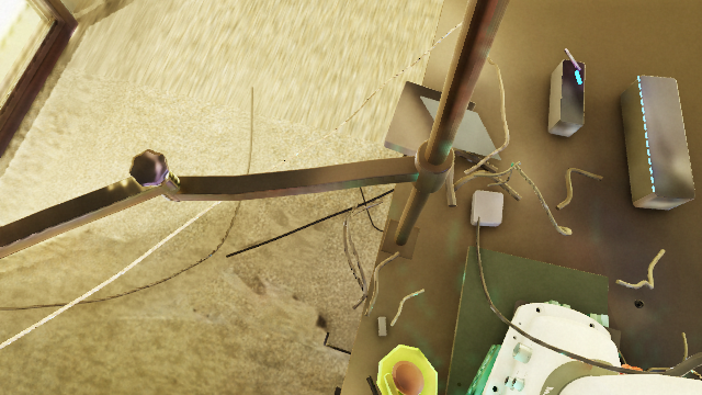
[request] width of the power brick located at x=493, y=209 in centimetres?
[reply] Close to 5.2 cm.
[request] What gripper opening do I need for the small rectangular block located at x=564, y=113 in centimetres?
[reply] My estimate is 6.1 cm.
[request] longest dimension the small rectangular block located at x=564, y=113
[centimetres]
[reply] Best guess, 15.5 cm.
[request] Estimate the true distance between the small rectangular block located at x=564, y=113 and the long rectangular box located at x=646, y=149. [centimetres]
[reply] ~14.5 cm
